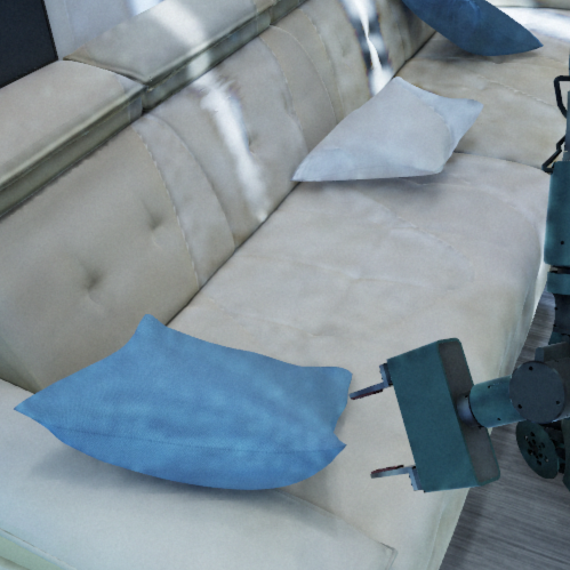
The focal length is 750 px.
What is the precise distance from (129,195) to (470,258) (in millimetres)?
724

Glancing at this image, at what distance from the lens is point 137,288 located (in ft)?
4.749

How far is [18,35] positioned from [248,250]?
659 millimetres

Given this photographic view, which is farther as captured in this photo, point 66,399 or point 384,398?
point 384,398

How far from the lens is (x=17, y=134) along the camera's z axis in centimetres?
133.3

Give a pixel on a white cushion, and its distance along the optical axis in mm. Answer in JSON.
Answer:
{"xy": [400, 137], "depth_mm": 1784}

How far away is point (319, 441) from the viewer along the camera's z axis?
36.24 inches

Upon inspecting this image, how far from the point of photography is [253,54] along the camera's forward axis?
1.916 meters

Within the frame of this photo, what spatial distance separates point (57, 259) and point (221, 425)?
53.6 cm

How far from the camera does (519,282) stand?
5.243 feet

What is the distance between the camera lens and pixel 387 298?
150.3 cm

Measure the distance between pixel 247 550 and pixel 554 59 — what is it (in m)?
2.096

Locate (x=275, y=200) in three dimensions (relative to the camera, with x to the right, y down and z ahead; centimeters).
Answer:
(-2.3, -21.1, 185.9)

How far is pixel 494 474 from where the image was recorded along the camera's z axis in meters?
0.782

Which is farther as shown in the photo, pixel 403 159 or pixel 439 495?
pixel 403 159

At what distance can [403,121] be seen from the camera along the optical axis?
182.0 cm

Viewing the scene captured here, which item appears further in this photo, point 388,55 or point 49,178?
point 388,55

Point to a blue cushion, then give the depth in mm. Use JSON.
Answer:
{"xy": [225, 394], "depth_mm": 978}

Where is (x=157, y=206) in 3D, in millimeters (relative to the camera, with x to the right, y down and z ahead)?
(-261, -161, 1515)
